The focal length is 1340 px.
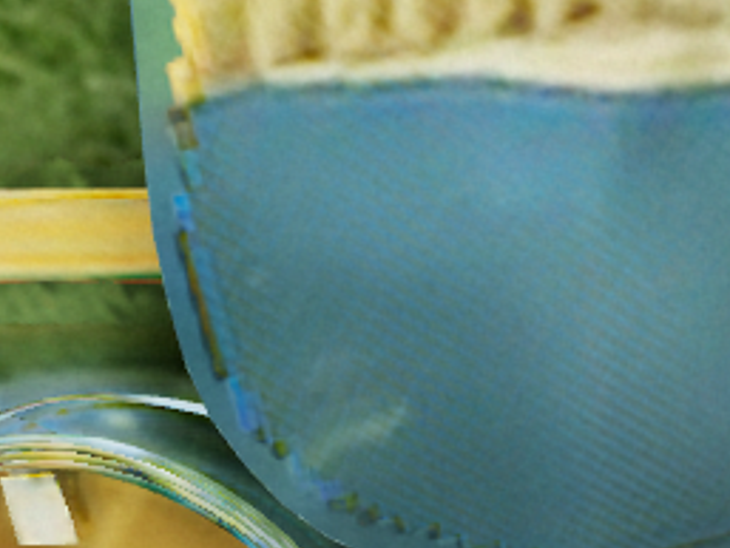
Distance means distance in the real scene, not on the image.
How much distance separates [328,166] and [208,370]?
0.081 ft

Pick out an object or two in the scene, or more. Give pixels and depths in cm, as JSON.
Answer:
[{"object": "paper snippet", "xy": [44, 492], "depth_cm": 16.2}]

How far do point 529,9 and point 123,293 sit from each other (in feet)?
0.17

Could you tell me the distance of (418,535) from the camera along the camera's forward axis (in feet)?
0.46

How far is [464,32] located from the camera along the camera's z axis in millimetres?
119

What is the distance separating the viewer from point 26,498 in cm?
16.3

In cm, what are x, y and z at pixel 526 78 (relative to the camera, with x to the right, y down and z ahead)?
(1.5, -1.8, 12.0)

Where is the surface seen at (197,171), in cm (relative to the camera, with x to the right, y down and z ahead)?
(-1.5, -1.0, 12.8)

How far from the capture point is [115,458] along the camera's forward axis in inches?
5.74

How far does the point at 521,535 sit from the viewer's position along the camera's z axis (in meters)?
0.14

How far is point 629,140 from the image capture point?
121mm

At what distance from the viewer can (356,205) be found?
0.13 meters

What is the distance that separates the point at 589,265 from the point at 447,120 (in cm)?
2.0

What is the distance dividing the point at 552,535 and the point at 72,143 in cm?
6.2

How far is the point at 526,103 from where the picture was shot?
121 millimetres
